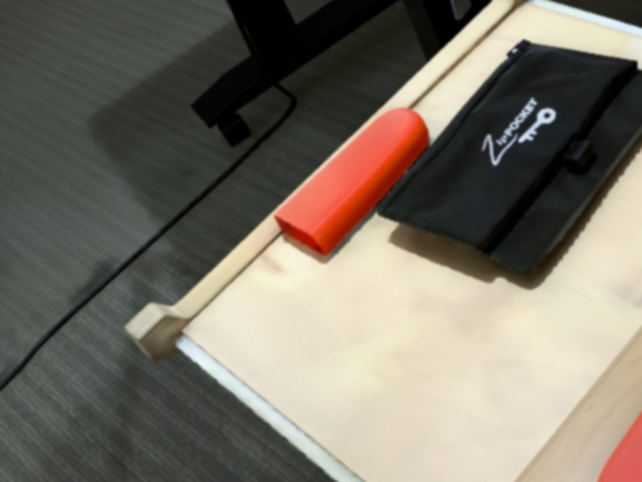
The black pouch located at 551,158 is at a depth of 650 millimeters.
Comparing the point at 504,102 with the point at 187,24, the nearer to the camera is the point at 504,102.
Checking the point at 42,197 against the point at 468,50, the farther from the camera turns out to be the point at 42,197.
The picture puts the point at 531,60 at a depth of 704 millimeters.
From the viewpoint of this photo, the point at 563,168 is 655 millimeters away.
